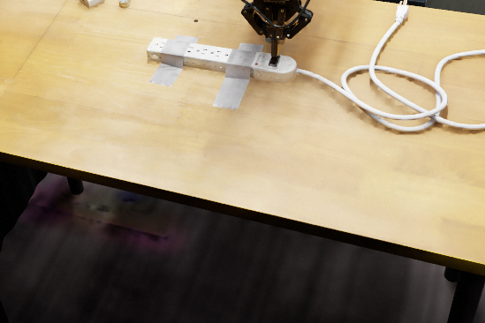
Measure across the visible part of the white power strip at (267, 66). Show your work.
Actual size: about 8.5 cm
Edge pixels: (251, 64), (297, 71)
Size in pixels = sqrt((297 - 251)^2 + (71 - 64)^2) = 47 px
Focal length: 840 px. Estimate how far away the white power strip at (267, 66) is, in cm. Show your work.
Distance = focal length * actual size / size in pixels = 840 * 8.5 / 47 = 151.9 cm
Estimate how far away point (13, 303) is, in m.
2.187
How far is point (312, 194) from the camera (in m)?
1.365
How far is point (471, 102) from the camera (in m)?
1.470
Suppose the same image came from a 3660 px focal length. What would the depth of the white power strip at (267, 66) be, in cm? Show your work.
Distance = focal length * actual size / size in pixels = 3660 * 8.5 / 47 = 661.9 cm
